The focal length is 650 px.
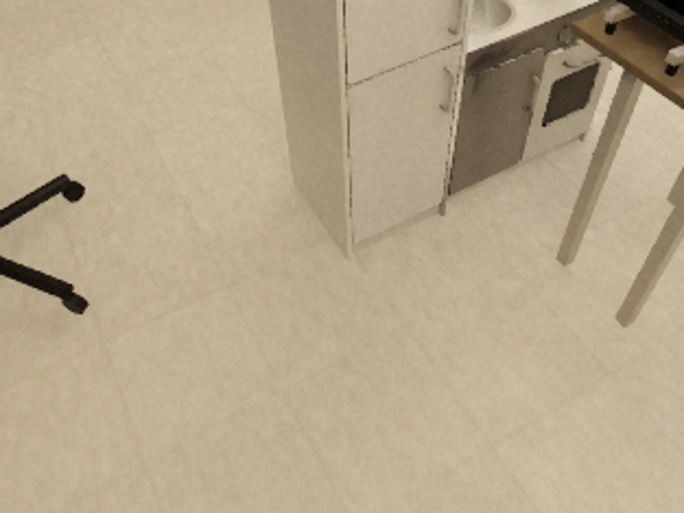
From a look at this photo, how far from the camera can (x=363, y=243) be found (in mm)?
1619

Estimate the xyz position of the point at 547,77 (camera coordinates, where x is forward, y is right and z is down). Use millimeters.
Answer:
(1488, 481, -420)

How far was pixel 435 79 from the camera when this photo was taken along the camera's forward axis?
4.220 feet

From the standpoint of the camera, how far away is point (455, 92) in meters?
1.355

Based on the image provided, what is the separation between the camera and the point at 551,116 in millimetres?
1632

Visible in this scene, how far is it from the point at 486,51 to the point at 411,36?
242 millimetres

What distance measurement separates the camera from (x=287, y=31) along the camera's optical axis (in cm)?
129.0

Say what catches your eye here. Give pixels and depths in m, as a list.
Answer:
- fridge door (381, 103): 1.256 m
- cupboard door (499, 140): 1.579 m

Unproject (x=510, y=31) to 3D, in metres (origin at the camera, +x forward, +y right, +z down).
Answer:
(1.334, 0.358, -0.477)

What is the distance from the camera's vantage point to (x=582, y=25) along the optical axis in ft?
3.866

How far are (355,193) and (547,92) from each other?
1.762 feet

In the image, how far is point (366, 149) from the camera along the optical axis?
1.336 metres

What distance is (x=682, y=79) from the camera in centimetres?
107.8
